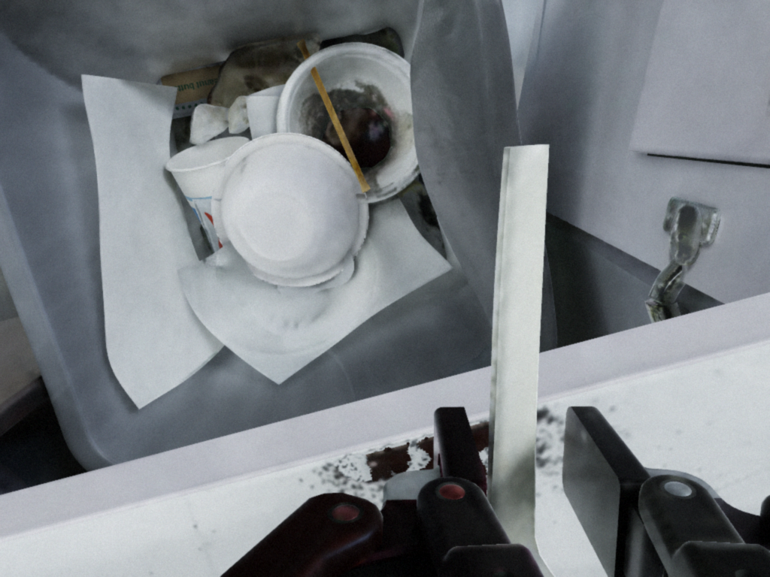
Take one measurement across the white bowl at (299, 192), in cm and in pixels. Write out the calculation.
Real span ≈ 14.9 cm
Opposite edges: (233, 153), (344, 259)
Span in the image = √((344 - 233)² + (259 - 153)²) = 153 px
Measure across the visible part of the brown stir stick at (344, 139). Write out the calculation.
Real span ≈ 13.2 cm
Opposite edges: (313, 67), (366, 191)
Span in the image = √((366 - 313)² + (191 - 67)²) = 135 px
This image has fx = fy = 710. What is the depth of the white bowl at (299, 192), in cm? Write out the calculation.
Distance = focal length · real span / span in the image = 710 · 14.9 / 153 = 69.1 cm
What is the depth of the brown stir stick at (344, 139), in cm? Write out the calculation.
Distance = focal length · real span / span in the image = 710 · 13.2 / 135 = 69.4 cm
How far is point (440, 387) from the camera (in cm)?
24.5
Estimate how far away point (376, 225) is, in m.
0.712
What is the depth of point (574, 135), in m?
0.626
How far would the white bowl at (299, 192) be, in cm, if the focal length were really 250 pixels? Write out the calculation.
Distance = focal length · real span / span in the image = 250 · 14.9 / 153 = 24.3 cm
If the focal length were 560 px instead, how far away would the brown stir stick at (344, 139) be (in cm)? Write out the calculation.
Distance = focal length · real span / span in the image = 560 · 13.2 / 135 = 54.8 cm
